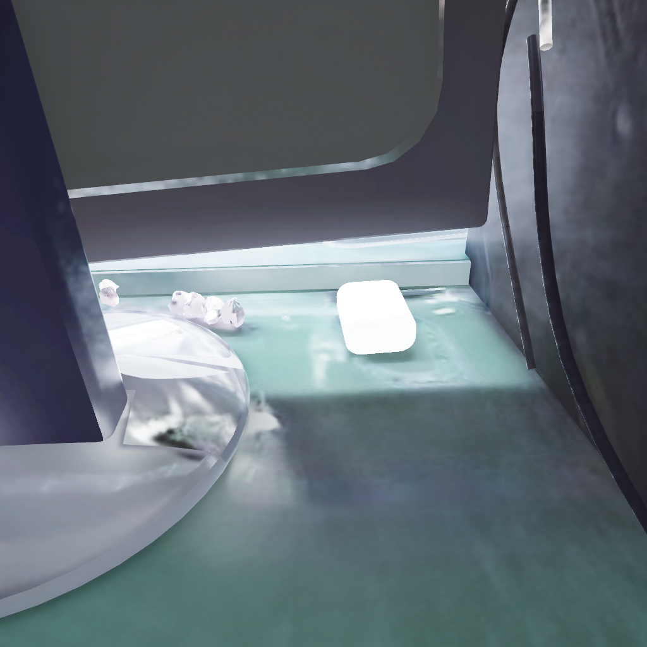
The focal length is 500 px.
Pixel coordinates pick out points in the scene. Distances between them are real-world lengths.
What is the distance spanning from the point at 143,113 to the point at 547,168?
18.2 cm

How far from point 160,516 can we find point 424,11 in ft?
0.653

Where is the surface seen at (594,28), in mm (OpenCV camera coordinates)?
(107, -116, 198)

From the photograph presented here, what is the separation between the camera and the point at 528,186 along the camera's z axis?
0.261m

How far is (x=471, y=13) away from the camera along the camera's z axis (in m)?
0.201

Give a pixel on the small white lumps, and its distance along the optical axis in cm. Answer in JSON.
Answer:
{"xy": [188, 304], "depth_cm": 31.5}

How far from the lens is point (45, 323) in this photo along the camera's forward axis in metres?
0.176

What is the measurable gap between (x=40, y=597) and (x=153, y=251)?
0.468ft

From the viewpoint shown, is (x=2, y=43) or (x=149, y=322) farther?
(x=149, y=322)

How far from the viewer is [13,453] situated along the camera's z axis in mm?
200

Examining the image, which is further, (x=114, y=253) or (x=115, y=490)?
(x=114, y=253)

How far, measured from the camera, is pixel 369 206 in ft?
0.765

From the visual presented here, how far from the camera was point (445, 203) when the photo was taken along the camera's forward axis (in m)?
0.235

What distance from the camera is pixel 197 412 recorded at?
226 millimetres

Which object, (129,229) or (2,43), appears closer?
(2,43)

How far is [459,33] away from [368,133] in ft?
0.217

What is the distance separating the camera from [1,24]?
0.472ft

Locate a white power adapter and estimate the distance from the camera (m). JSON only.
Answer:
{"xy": [381, 310], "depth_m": 0.281}

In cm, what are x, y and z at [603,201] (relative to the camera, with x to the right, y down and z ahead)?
(11.1, -4.9, 20.0)
